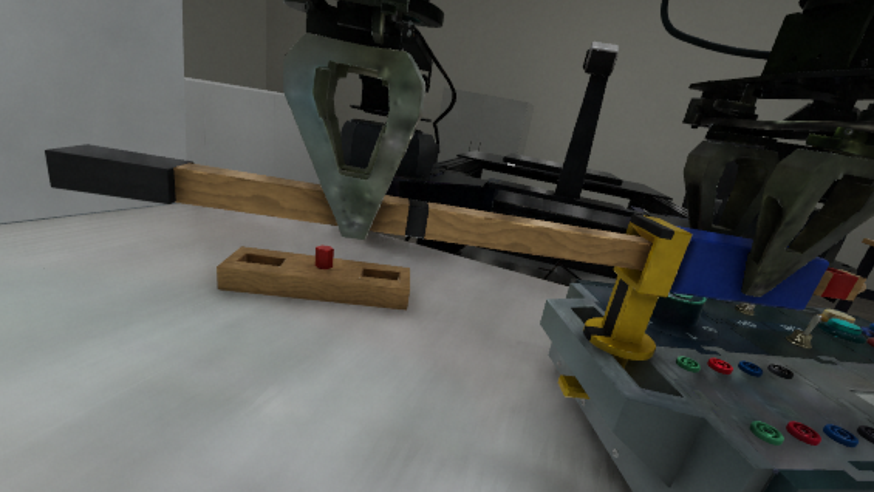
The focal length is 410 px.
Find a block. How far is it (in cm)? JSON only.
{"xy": [260, 274], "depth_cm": 40.9}
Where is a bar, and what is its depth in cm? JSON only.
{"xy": [166, 181], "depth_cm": 17.8}
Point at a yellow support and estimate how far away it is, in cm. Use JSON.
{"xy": [635, 310], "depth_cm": 24.2}
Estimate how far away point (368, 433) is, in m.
0.271
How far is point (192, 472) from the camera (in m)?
0.222
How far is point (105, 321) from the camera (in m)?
0.332
